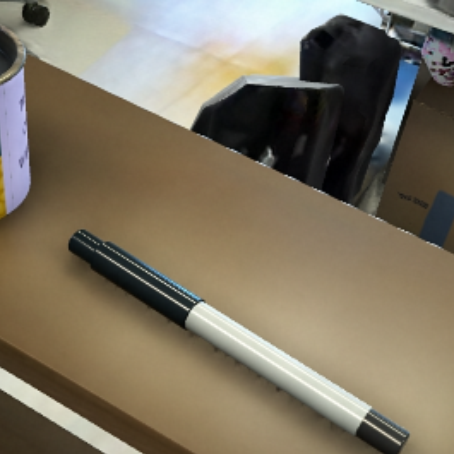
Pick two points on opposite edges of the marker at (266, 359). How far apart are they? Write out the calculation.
Physical span ≈ 8.1 cm
Opposite edges: (190, 311), (402, 446)
Span in pixels = √((402 − 190)² + (446 − 311)²) = 251 px
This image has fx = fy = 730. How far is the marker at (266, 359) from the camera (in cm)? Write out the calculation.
Distance from the camera = focal length × physical span / span in pixels = 730 × 8.1 / 251 = 23.6 cm
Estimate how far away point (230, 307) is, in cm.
26.2
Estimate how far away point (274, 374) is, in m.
0.231
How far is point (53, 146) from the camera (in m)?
0.314
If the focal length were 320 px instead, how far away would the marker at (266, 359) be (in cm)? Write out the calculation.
Distance from the camera = focal length × physical span / span in pixels = 320 × 8.1 / 251 = 10.3 cm
